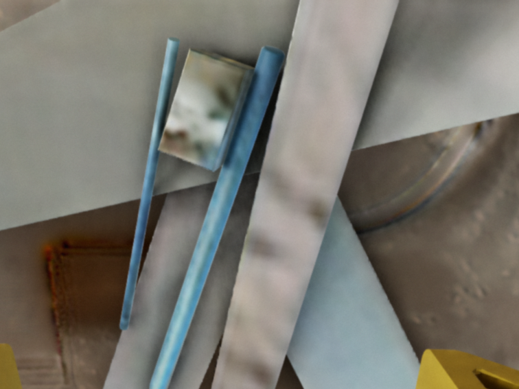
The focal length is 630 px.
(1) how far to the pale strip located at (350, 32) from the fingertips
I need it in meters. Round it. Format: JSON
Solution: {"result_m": 0.11}
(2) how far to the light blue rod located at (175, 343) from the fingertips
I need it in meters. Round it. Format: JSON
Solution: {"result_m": 0.15}
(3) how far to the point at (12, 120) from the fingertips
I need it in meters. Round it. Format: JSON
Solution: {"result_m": 0.16}
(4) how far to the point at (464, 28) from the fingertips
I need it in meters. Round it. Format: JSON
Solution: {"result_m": 0.14}
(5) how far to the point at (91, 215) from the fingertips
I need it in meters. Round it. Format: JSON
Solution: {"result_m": 0.20}
